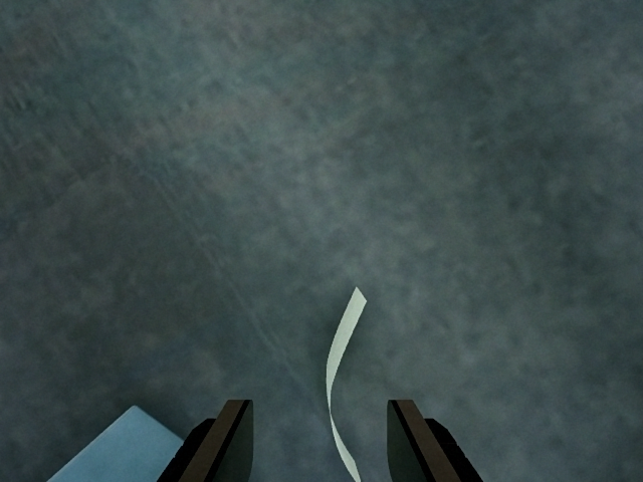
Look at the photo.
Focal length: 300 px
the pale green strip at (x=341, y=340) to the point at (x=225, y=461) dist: 56 mm.
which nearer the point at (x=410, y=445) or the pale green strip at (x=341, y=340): The point at (x=410, y=445).
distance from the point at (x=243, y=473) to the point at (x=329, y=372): 44 mm.
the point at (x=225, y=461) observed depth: 67 mm.
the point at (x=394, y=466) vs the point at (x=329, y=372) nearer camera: The point at (x=394, y=466).
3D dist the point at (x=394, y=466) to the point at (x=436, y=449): 23 mm.
